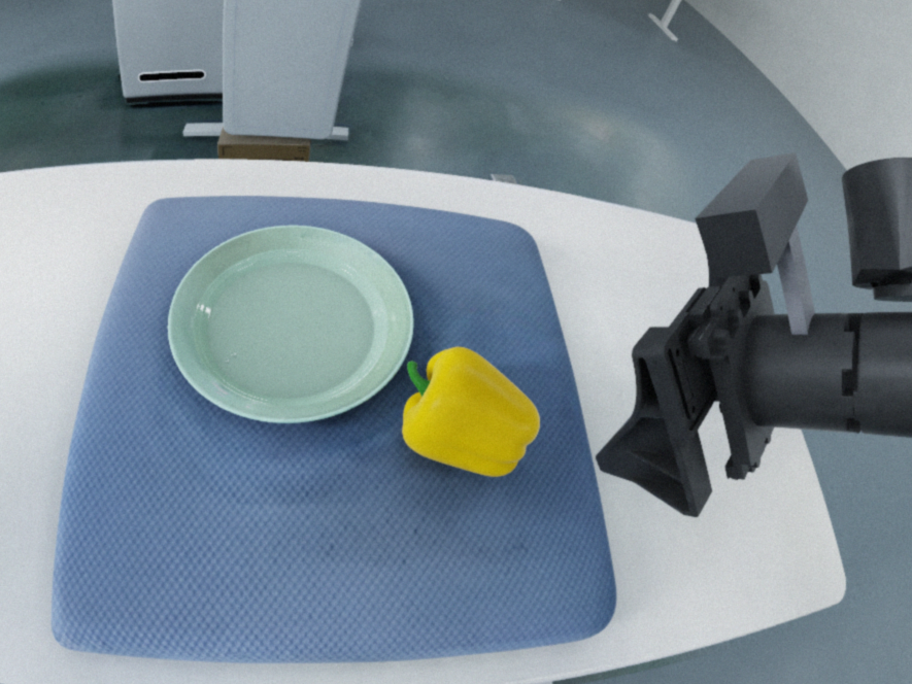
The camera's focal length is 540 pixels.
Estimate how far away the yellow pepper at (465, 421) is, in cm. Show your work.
Physical span ≈ 7.7 cm
Edges: (452, 466), (484, 359)
Span in pixels = √((484 − 452)² + (466 − 359)²) = 112 px
Distance = focal length × physical span / span in pixels = 540 × 7.7 / 112 = 37.1 cm
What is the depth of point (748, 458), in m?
0.240
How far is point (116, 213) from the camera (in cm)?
50.8
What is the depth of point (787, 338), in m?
0.212
